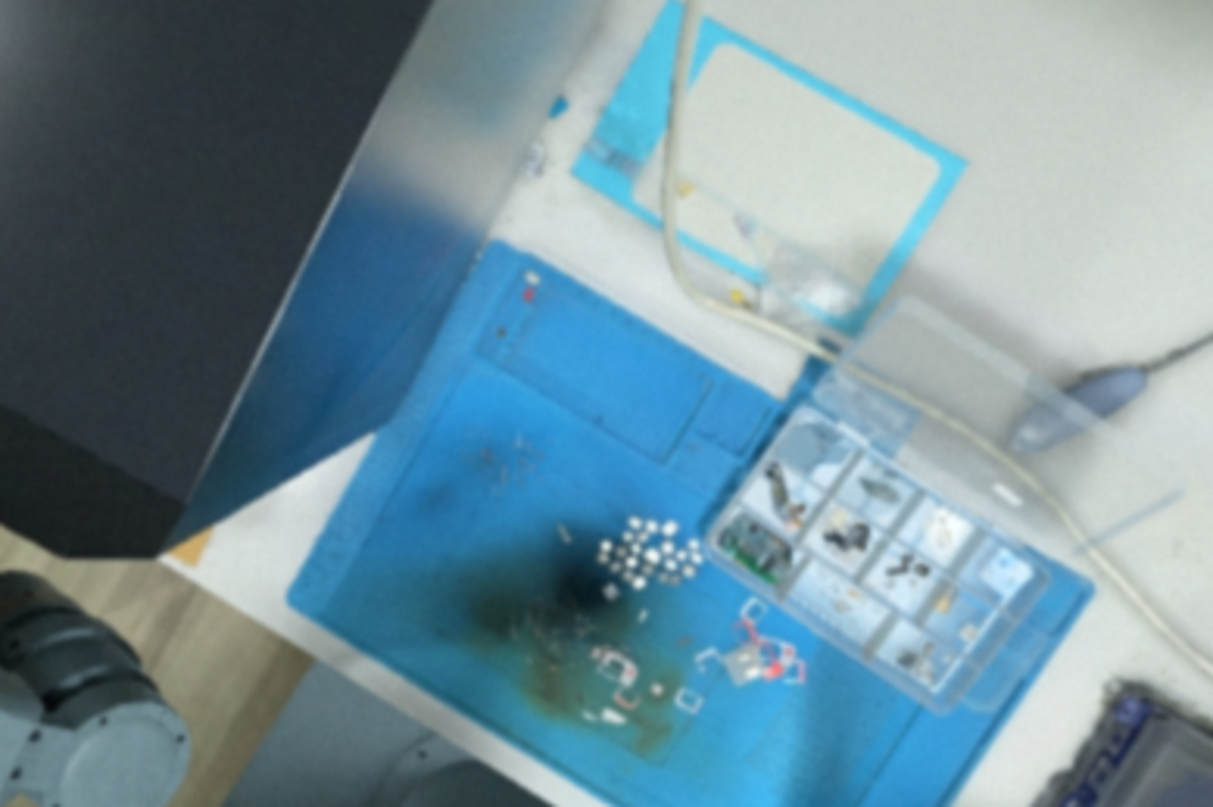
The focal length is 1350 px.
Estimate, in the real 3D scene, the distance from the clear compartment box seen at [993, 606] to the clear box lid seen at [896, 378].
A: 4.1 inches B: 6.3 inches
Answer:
B
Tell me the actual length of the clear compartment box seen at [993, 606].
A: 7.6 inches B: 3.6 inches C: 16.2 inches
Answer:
A
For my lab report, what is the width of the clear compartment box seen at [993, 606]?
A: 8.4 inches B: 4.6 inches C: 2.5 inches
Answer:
B
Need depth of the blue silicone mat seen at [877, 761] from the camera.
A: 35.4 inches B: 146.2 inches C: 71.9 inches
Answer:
A
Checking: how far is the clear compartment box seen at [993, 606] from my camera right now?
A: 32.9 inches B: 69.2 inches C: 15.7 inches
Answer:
A
